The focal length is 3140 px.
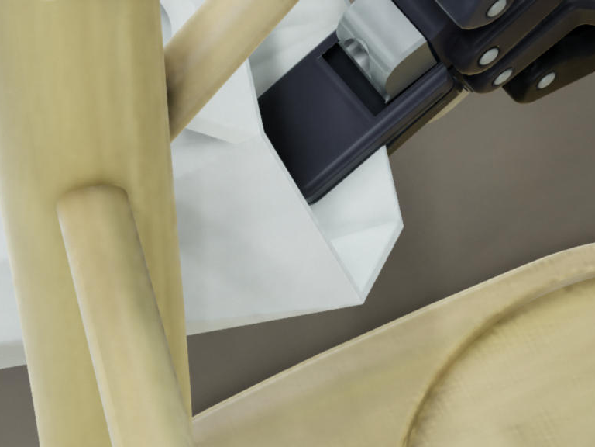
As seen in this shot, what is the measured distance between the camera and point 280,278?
1.771 feet

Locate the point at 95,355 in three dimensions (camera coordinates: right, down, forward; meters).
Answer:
(-0.025, 0.016, 0.392)

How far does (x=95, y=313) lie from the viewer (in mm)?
397

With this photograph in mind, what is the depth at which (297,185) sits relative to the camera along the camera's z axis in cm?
58.4

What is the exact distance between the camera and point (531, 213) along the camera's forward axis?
2.317ft

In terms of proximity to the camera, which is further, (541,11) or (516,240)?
(516,240)

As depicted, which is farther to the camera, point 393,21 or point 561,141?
point 561,141

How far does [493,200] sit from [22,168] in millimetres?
303

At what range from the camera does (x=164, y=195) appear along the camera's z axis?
0.43 meters

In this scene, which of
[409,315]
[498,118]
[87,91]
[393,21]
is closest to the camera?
[87,91]

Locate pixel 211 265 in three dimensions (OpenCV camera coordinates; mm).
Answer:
(-15, 7, 538)

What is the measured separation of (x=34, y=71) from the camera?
393mm

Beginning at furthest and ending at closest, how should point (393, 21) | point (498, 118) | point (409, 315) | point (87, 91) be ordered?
1. point (498, 118)
2. point (409, 315)
3. point (393, 21)
4. point (87, 91)

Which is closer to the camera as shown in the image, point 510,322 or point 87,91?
point 87,91

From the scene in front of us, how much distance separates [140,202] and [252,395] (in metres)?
0.24

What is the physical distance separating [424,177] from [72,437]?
0.24 m

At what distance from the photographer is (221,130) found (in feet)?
1.68

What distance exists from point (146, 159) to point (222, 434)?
24.8 cm

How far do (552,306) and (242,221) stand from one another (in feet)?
0.54

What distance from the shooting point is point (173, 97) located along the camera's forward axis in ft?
1.42

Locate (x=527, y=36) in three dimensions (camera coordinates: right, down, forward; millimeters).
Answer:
(43, -35, 590)

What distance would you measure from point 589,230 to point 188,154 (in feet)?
0.66

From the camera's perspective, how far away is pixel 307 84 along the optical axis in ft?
1.93
